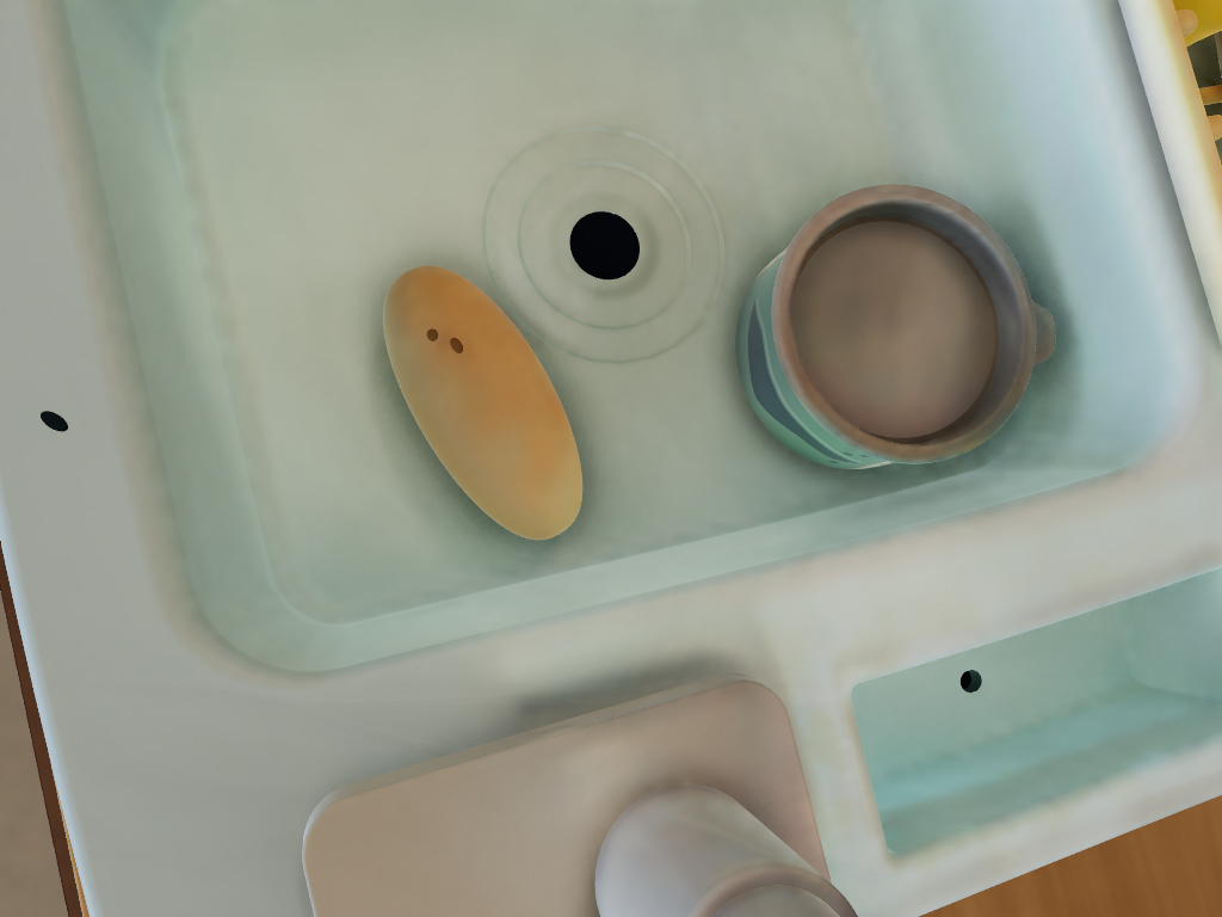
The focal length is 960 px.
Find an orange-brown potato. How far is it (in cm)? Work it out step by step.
Position in the image: (458, 393)
Endpoints: (408, 269), (559, 533)
Size in pixels = sqrt((559 - 408)^2 + (533 - 269)^2) = 304 px
Real size ≈ 6.6 cm
Depth = focal length * real size / size in pixels = 960 * 6.6 / 304 = 20.8 cm
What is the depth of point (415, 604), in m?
0.22
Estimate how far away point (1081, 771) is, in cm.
19.6
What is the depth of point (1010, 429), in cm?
25.2
